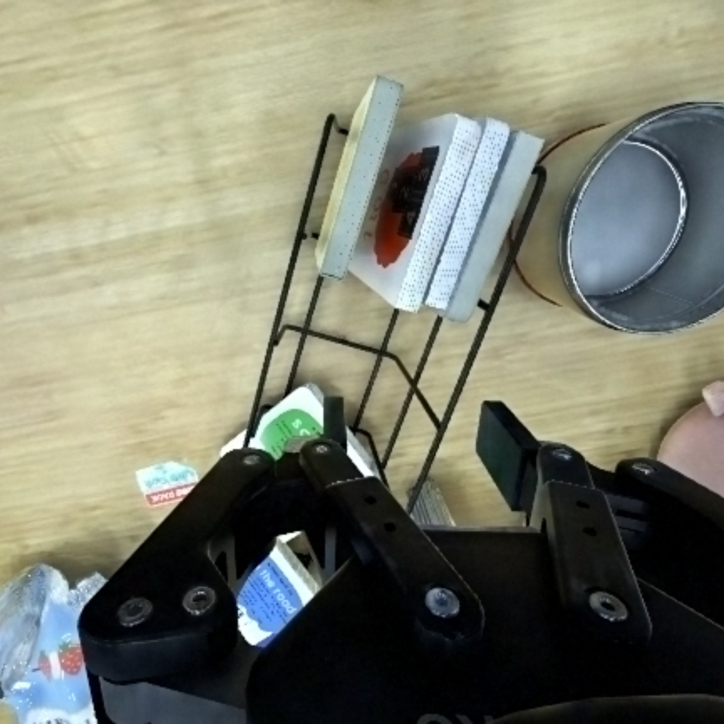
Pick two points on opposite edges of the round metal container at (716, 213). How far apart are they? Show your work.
Physical size: about 12.1 cm
Opposite edges: (631, 333), (681, 104)
Size in pixels = sqrt((681 - 631)^2 + (333 - 104)^2) = 234 px
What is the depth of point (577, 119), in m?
0.286
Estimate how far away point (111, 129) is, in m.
0.282
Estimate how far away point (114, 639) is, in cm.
6.5
